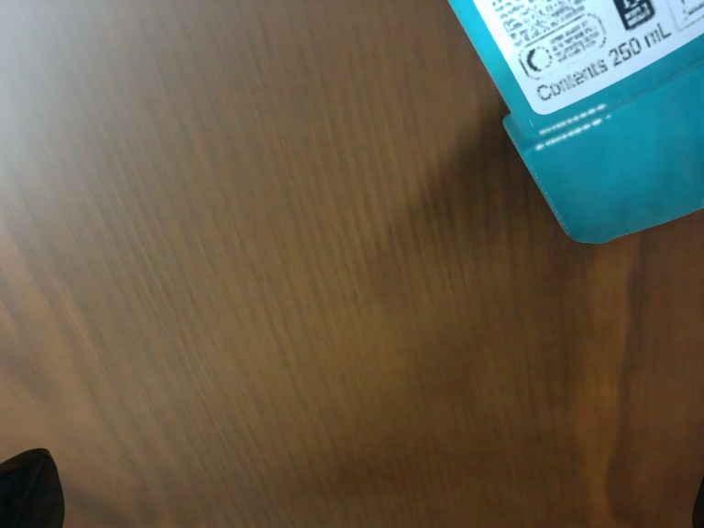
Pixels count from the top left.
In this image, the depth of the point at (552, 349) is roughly 20.4 cm.
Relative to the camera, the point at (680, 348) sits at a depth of 20.3 cm.
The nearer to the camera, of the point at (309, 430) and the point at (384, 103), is the point at (384, 103).
